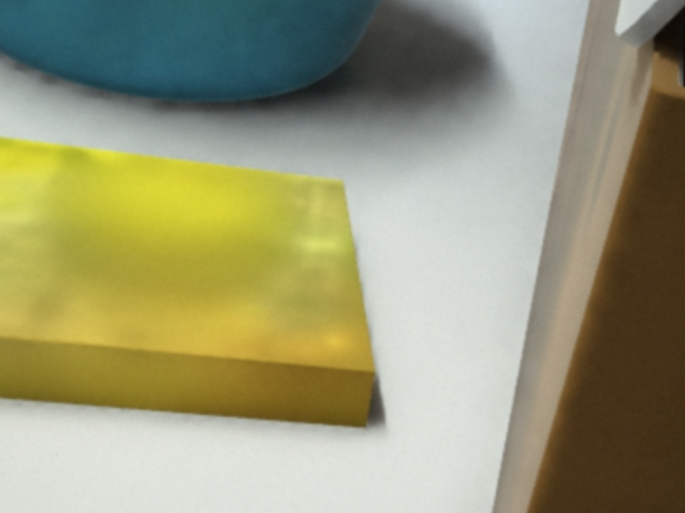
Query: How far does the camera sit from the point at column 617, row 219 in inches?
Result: It's roughly 5.1 inches from the lens.
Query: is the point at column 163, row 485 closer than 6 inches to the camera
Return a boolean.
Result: False
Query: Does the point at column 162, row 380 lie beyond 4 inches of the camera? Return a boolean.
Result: True
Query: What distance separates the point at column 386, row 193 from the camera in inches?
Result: Somewhere near 13.7 inches.
